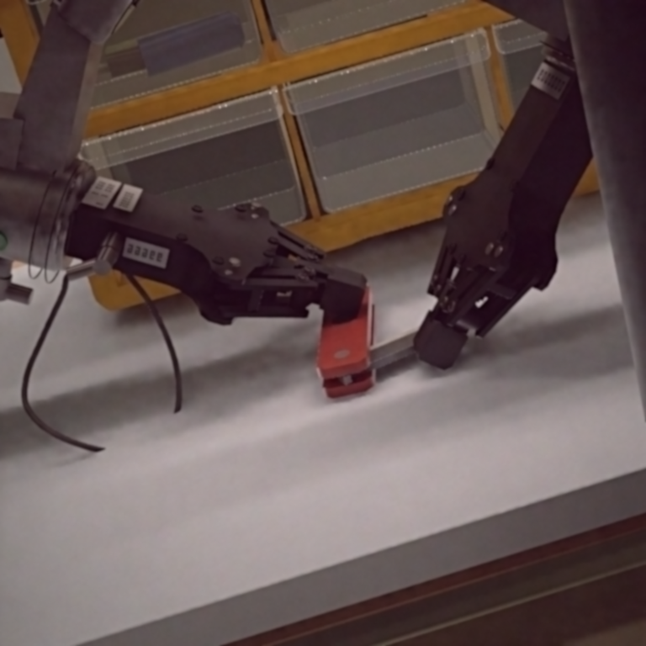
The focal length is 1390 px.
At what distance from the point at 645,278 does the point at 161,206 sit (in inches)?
15.16

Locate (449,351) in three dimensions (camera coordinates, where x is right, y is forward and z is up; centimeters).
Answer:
(5.8, 63.3, -1.3)

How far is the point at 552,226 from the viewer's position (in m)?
0.602

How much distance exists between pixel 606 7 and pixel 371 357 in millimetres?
350

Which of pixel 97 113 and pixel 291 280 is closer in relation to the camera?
pixel 291 280

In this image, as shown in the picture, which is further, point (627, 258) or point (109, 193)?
point (109, 193)

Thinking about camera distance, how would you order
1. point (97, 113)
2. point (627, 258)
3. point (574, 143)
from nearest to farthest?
point (627, 258)
point (574, 143)
point (97, 113)

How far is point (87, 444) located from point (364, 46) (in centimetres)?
27.3

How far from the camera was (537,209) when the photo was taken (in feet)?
1.971

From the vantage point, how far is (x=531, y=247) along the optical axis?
1.983ft

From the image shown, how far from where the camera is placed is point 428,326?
0.633 metres

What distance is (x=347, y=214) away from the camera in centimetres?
80.3

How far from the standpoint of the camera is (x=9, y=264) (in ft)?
2.282

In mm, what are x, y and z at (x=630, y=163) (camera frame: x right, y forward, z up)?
(72, 325, 37)

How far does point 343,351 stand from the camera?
646 millimetres

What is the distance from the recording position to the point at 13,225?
0.657 metres

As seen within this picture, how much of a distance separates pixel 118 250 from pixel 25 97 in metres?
0.082
